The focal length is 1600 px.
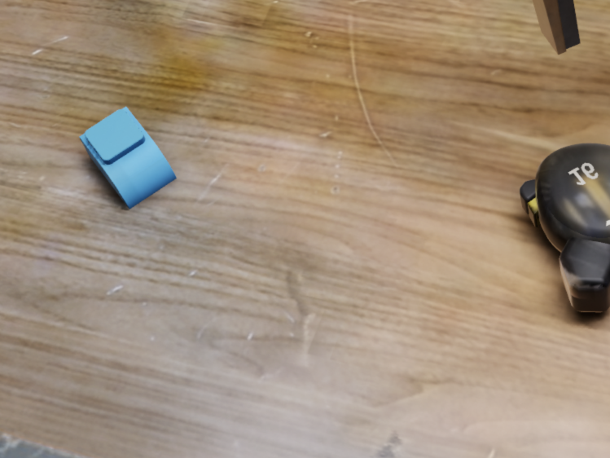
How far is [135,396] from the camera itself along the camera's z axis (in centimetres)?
82.2

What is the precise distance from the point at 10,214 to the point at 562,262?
1.035 feet

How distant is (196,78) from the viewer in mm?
926

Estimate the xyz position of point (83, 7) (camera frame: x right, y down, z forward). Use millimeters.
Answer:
(-135, -134, 973)

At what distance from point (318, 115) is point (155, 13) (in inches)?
5.24

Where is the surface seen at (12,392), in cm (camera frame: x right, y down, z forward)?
(-15.3, 8.6, 83.8)

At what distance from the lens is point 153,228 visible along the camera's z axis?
0.876 m

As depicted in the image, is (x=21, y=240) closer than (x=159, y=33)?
Yes

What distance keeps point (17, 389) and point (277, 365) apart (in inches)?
5.48

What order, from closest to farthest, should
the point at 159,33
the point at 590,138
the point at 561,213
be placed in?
the point at 561,213 < the point at 590,138 < the point at 159,33

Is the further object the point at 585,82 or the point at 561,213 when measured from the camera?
the point at 585,82

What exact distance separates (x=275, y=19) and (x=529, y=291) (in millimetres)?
240

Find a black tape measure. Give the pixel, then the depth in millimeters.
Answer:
(602, 182), 796 millimeters

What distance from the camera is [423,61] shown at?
901 mm

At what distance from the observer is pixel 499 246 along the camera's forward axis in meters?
0.827

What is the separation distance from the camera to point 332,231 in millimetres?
852

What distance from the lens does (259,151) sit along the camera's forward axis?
0.890 m

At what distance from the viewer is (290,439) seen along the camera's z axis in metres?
0.792
